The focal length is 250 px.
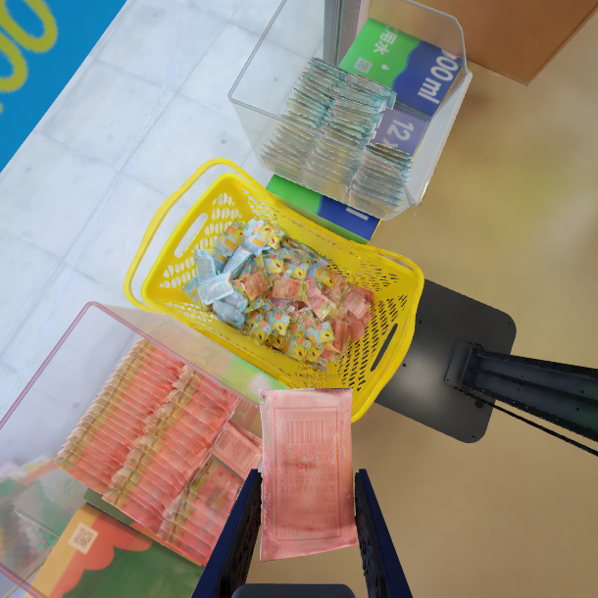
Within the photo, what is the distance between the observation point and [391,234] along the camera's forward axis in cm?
134.3

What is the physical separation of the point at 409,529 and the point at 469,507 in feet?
1.016

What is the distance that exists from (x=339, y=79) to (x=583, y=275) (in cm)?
173.6

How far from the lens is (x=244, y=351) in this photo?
466 millimetres

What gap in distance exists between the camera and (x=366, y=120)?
406mm

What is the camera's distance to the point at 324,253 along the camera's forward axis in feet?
1.907

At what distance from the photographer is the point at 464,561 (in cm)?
119.0

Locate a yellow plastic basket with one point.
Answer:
(398,346)

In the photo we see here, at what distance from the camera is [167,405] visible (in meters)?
0.382

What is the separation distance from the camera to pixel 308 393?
0.435 feet

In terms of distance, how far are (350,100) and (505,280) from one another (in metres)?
1.378

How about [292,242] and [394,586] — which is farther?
[292,242]

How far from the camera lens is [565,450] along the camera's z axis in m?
1.195

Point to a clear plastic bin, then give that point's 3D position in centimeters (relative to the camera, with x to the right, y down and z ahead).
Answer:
(372, 35), at (11.8, -42.3, 36.6)

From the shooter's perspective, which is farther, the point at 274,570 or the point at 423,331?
the point at 274,570

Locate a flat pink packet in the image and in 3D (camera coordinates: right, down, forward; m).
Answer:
(307, 419), at (0.005, 0.060, 0.132)

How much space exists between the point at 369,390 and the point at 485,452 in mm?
1276

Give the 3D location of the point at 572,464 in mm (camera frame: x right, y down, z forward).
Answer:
(1360, 810, 1188)

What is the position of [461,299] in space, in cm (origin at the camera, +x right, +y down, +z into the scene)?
(64.6, -0.5, 94.1)

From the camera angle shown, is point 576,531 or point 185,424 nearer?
point 185,424
